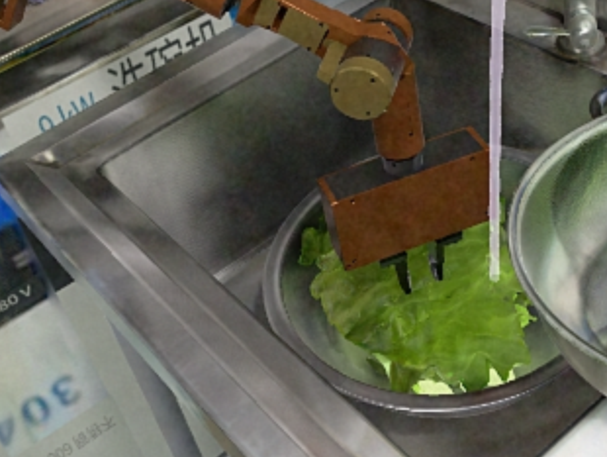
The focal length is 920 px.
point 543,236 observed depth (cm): 68
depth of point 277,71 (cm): 99
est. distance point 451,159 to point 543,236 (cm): 17
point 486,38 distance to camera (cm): 96
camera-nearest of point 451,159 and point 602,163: point 602,163
